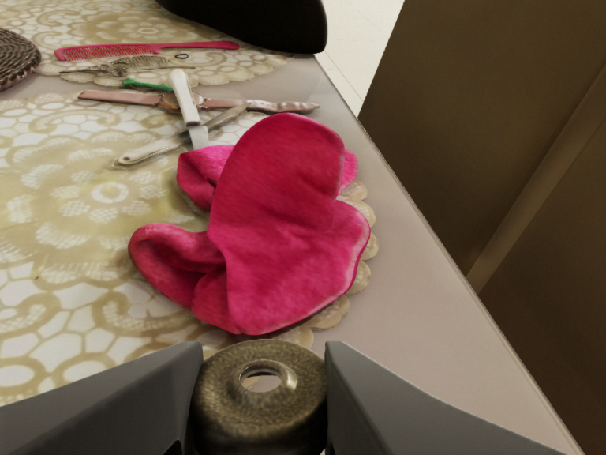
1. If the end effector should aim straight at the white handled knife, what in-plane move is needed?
left by 0.091 metres; up by 0.011 metres
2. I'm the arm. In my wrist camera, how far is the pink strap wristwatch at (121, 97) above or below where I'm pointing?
up by 0.026 metres
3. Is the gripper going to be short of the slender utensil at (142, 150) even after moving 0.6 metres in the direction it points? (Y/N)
N
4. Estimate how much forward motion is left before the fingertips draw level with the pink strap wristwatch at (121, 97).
about 0.410 metres
